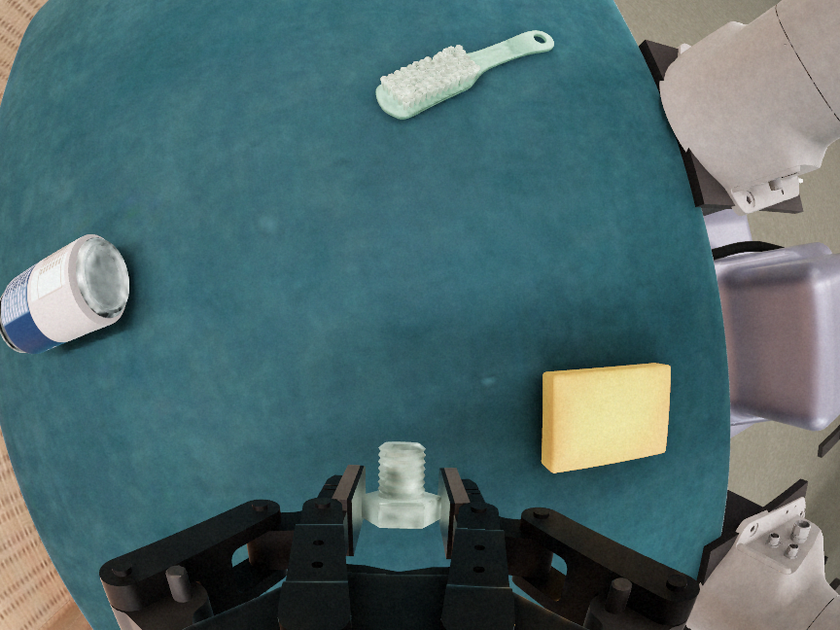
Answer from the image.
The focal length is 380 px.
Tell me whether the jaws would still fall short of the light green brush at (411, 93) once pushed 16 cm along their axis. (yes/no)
no
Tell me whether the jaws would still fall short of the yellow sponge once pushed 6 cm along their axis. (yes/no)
yes
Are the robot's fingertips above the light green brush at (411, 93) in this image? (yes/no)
No.
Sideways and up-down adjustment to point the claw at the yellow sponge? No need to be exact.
13 cm right and 1 cm up should do it.
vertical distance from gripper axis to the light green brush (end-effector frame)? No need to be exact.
22 cm up in the wrist view.
